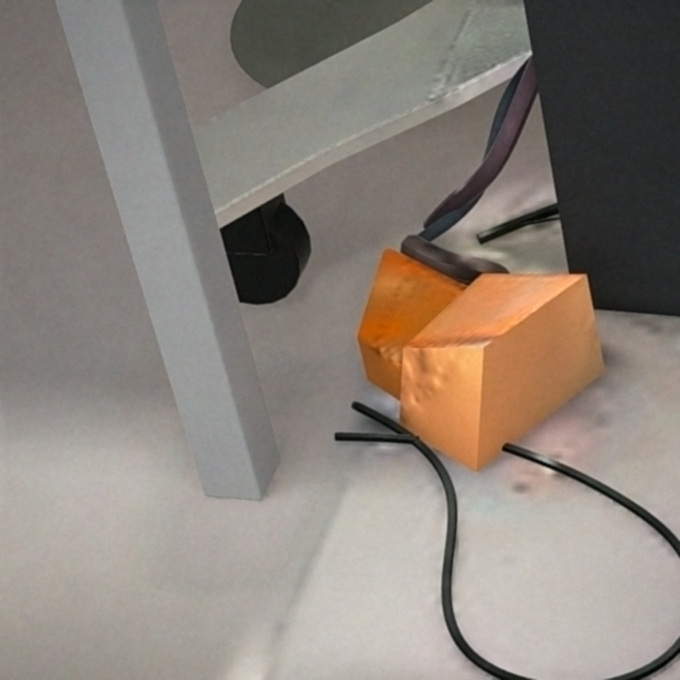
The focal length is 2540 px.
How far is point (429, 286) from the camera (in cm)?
164.9
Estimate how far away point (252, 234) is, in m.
1.685
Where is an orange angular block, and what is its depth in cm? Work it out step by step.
Position in the image: (490, 376)
Endpoints: (360, 350), (591, 381)
Size in the image = √((591 - 360)² + (381 - 350)²) = 233 px
Real size ≈ 14.8 cm
Distance = focal length × real size / size in the image = 2540 × 14.8 / 233 = 161.3 cm
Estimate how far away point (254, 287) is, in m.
1.725
